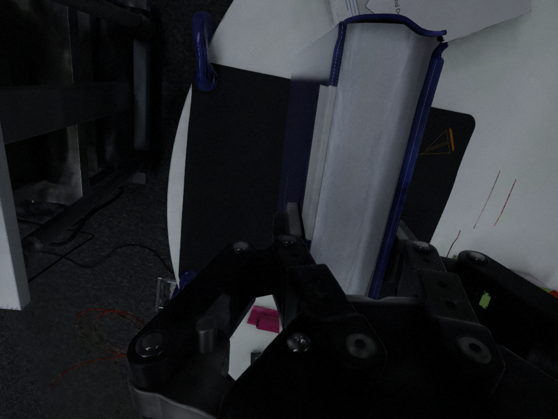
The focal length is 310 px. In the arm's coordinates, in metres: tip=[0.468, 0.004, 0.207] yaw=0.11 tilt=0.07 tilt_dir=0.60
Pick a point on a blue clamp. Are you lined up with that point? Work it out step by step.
Blue clamp: pixel (199, 21)
Where the gripper would land: (291, 140)
Offset right in the picture ≈ -0.117 m
Offset up in the picture ≈ 0.127 m
Picture right, in the arm's axes = (cos(yaw), sin(yaw)) = (cos(0.11), sin(0.11)) = (0.994, 0.110)
Picture up, in the arm's axes = (-sin(yaw), cos(yaw)) = (-0.110, 0.994)
Move = offset right · picture right + offset up · picture up = -0.117 · (0.994, 0.110) + 0.127 · (-0.110, 0.994) = (-0.130, 0.113) m
New position = tip + move = (0.468, 0.004) + (-0.130, 0.113) = (0.338, 0.117) m
Distance to move = √((-0.130)² + 0.113²) = 0.172 m
Lined up (within 0.02 m)? 0.172 ≥ 0.02, so no
